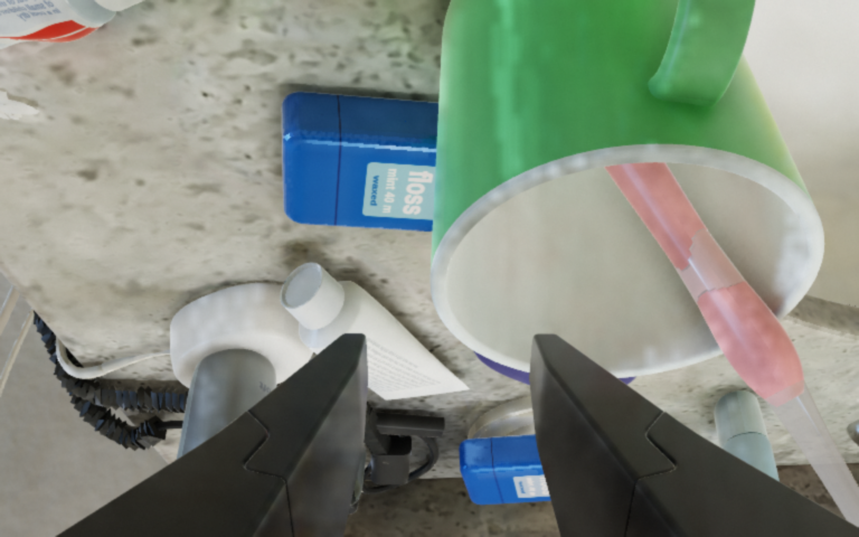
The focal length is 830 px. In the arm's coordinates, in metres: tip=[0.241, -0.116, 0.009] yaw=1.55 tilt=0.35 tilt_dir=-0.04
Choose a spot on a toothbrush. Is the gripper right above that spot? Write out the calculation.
Toothbrush: pixel (738, 327)
Going straight down, the gripper lands at: (447, 251)
Error right in the picture ≈ 0.060 m
Error up in the picture ≈ -0.019 m
Picture right, in the arm's axes = (cos(yaw), sin(yaw)) = (cos(1.55), sin(1.55)) = (0.021, 1.000)
Picture up, in the arm's axes = (-sin(yaw), cos(yaw)) = (-1.000, 0.021)
Move = error right × picture right + error up × picture up = 0.060 × (0.021, 1.000) + (-0.019) × (-1.000, 0.021) = (0.020, 0.060) m
New position = tip + move = (0.241, -0.116) + (0.020, 0.060) = (0.261, -0.056) m
Distance to move = √(0.020² + 0.060²) = 0.063 m
Lined up (within 0.02 m)? 0.063 ≥ 0.02, so no
